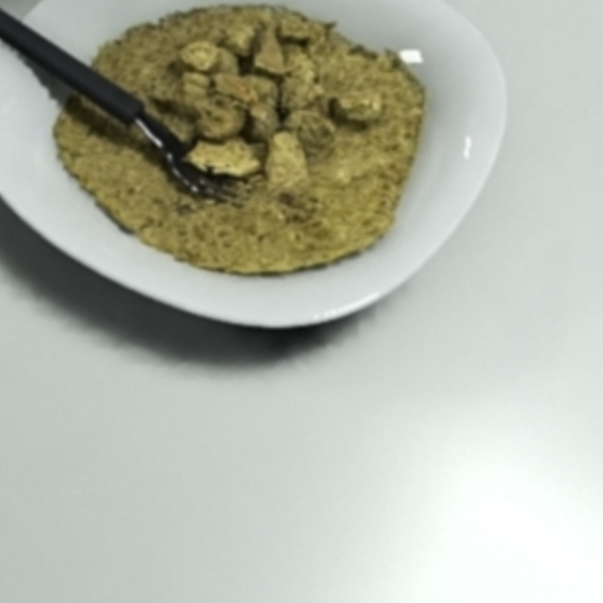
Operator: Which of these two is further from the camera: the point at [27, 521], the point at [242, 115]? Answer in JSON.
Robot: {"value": "point at [242, 115]"}
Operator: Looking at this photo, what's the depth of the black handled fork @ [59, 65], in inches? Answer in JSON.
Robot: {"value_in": 12.3}
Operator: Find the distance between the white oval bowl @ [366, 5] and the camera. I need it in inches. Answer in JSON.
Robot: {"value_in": 14.2}
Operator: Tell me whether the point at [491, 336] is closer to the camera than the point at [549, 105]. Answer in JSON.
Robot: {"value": true}
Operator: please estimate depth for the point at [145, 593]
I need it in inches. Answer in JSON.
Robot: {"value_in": 10.2}
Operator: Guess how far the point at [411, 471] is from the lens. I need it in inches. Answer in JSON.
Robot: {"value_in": 11.3}
